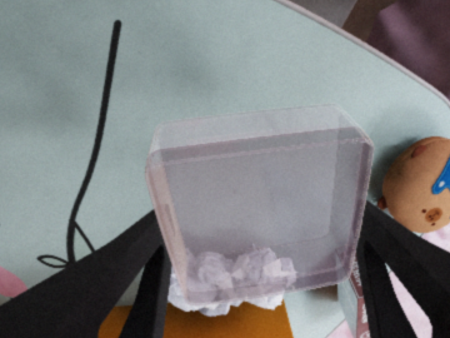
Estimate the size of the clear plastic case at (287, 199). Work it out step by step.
Actual size ≈ 6.3 cm
Opposite edges: (156, 216), (367, 190)
Apparent size = √((367 − 156)² + (216 − 190)²) = 213 px
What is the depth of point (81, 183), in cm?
15.1
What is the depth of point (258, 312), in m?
0.199
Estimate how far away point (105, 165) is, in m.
0.148
